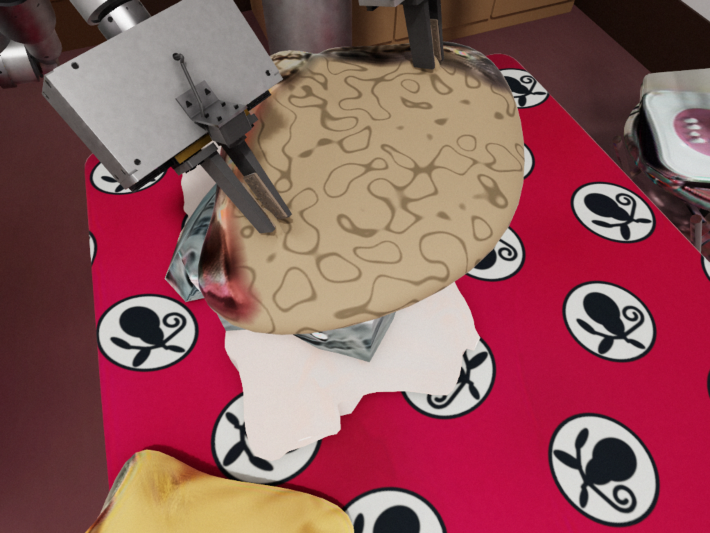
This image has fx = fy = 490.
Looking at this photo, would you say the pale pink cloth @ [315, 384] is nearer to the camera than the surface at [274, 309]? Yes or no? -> No.
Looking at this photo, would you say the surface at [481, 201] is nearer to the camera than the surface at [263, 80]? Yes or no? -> No.
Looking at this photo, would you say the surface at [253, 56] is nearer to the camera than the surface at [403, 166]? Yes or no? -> Yes.
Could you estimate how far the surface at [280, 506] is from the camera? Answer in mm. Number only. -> 471
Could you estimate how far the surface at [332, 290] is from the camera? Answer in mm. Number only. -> 416
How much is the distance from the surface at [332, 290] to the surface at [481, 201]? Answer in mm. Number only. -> 170
